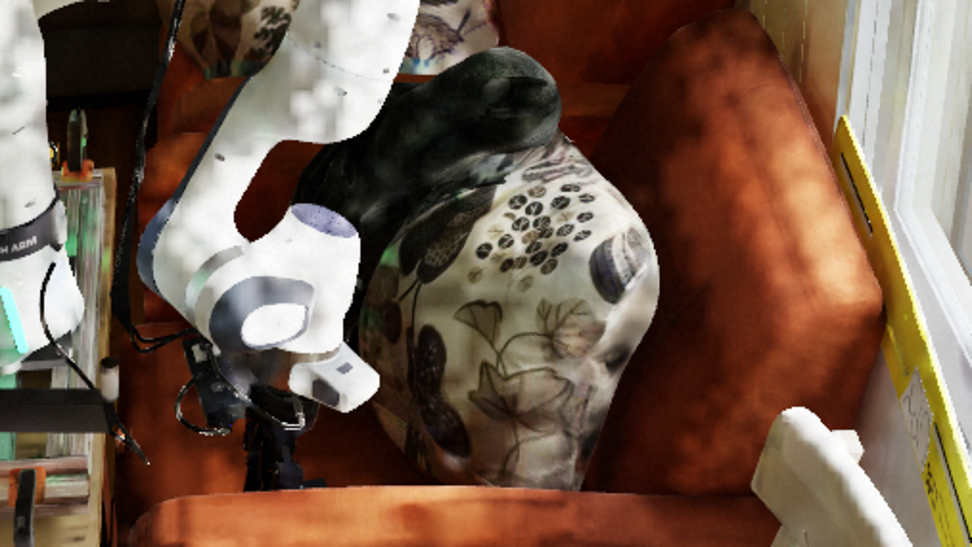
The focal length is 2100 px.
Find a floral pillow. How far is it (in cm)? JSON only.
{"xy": [518, 319], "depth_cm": 213.7}
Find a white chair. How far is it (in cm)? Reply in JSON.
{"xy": [850, 521], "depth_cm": 167.1}
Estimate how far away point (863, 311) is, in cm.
197.1
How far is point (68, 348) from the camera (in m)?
2.03
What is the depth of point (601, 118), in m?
2.65
